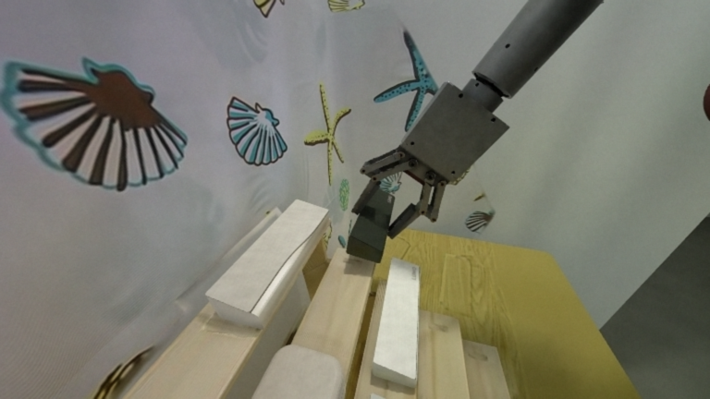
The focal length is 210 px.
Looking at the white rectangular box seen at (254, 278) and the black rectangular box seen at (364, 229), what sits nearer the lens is the white rectangular box.
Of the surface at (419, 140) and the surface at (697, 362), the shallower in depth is the surface at (419, 140).
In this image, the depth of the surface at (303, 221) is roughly 0.275 m.
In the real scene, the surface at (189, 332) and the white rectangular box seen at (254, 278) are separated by 0.068 m, point to point.
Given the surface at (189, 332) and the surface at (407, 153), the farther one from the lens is the surface at (407, 153).
